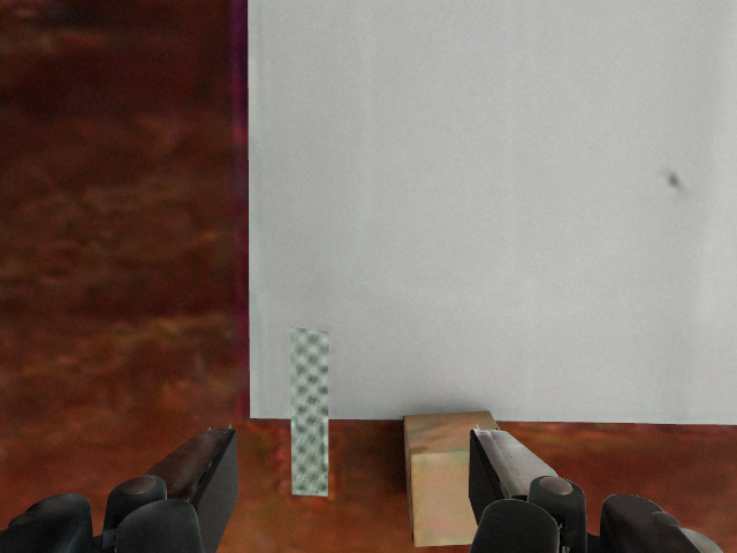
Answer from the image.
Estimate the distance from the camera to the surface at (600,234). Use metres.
around 0.194 metres
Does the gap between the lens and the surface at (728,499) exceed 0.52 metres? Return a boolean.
false
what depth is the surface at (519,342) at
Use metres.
around 0.200 metres
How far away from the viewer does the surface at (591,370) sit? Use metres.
around 0.201 metres
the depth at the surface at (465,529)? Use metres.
around 0.178 metres
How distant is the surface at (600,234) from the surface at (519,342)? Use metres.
around 0.044 metres
